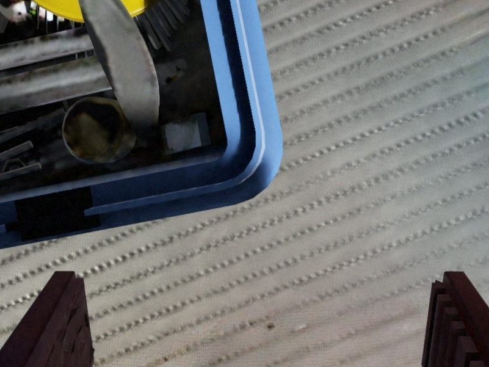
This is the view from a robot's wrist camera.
Query: What's the distance from the claw tips to the small round cap? Report lengths in m.
Result: ~0.136 m
Query: How far must the end effector travel sideways and vertically to aim directly at the blue plastic toolbox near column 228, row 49? Report lengths in m.
Result: 0.009 m left / 0.039 m up
Query: How far ahead of the fingertips, along the gripper's axis, is the blue plastic toolbox? Report lengths in m.
Result: ~0.083 m
Query: With respect to the gripper, is pixel column 201, row 186 located on the left or on the right?
Result: Left
Query: In the direction the gripper is pointing, how far off is pixel column 357, row 96? Report lengths in m.
Result: ~0.189 m
